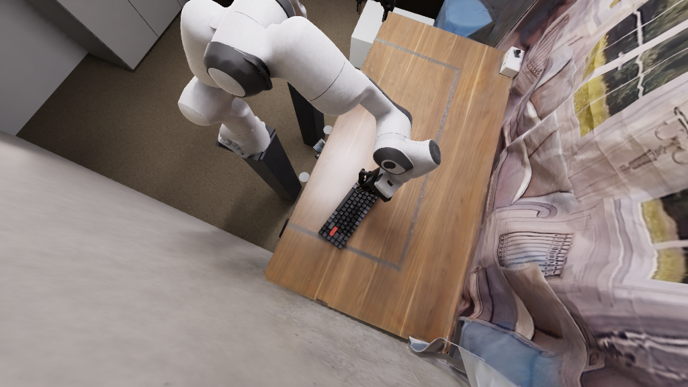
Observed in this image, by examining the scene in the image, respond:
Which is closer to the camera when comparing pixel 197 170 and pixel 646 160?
pixel 646 160

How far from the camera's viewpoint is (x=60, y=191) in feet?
2.741

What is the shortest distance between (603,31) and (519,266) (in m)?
0.800

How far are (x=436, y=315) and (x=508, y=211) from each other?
46.1 cm

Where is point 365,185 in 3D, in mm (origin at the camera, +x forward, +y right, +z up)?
(804, 78, 27)

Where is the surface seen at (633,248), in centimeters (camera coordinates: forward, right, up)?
(43.4, 55.7, -10.6)

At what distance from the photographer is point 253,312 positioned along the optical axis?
0.535 metres

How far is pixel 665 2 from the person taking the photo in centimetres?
51.9

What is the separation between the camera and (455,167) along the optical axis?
1.017 metres

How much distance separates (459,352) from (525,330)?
0.706 ft

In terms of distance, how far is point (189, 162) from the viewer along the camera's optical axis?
6.146 feet

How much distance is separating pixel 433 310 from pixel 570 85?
90.8 cm

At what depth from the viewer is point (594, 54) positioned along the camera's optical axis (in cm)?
63.1

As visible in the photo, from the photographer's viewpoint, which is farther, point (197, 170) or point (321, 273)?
point (197, 170)

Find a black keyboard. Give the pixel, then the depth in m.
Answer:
(342, 222), 0.913 m

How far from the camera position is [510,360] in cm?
52.9

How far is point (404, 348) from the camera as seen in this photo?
2.577 ft

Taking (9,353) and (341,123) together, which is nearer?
(9,353)
